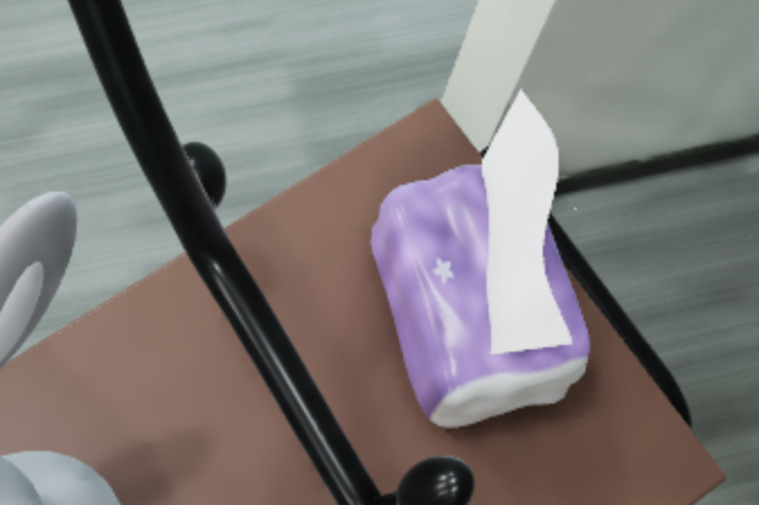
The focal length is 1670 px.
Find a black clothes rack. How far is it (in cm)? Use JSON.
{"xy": [176, 174], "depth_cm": 77.5}
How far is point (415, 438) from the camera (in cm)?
97.4
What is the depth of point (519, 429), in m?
0.983
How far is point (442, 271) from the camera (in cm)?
92.6
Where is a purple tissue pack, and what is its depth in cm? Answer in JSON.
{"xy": [471, 282], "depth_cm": 92.7}
